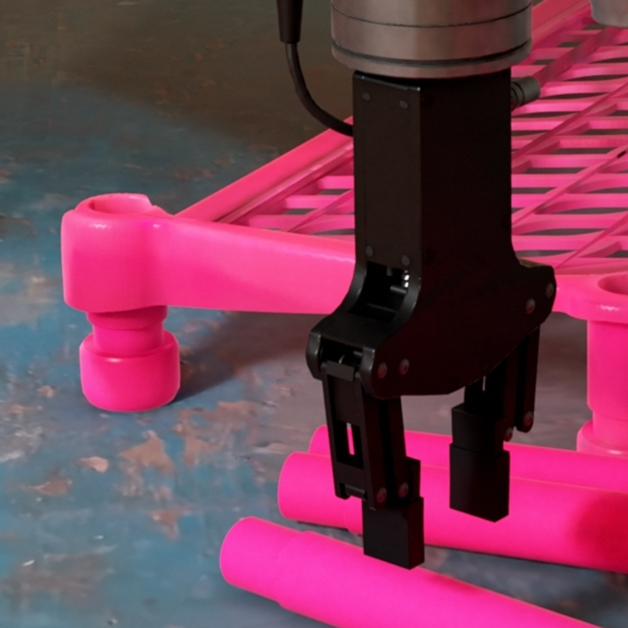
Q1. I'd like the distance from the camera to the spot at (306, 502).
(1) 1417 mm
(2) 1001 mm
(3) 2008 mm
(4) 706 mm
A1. (2)

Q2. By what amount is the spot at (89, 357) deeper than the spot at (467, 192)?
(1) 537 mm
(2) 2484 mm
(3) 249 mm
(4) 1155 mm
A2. (3)

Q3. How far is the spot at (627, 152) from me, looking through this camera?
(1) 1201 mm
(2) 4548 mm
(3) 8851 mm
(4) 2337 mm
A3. (1)

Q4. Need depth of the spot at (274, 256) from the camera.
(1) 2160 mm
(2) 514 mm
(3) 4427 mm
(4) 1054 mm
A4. (4)

